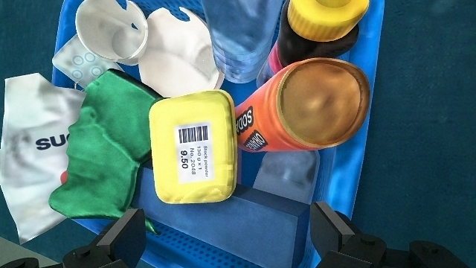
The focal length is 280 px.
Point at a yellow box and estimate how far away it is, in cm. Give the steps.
Location: (183, 144)
Edge pixels: (190, 93), (198, 203)
Span in the image = sqrt((198 - 190)^2 + (203 - 93)^2) = 110 px
Actual span: about 9.4 cm
Depth = focal length * actual span / span in the image = 280 * 9.4 / 110 = 23.9 cm
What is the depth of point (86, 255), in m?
0.096
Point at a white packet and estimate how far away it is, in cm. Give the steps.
Location: (36, 152)
Edge pixels: (34, 237), (46, 79)
Span in the image = sqrt((46 - 34)^2 + (237 - 79)^2) = 158 px
Actual span: about 17.9 cm
Depth = focal length * actual span / span in the image = 280 * 17.9 / 158 = 31.7 cm
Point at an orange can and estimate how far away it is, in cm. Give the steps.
Location: (336, 103)
Edge pixels: (299, 61), (306, 150)
Span in the image = sqrt((306 - 299)^2 + (150 - 61)^2) = 89 px
Actual span: about 5.0 cm
Depth = focal length * actual span / span in the image = 280 * 5.0 / 89 = 15.7 cm
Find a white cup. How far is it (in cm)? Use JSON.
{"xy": [111, 30], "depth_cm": 35.5}
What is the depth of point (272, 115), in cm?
16.0
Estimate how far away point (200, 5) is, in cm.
26.8
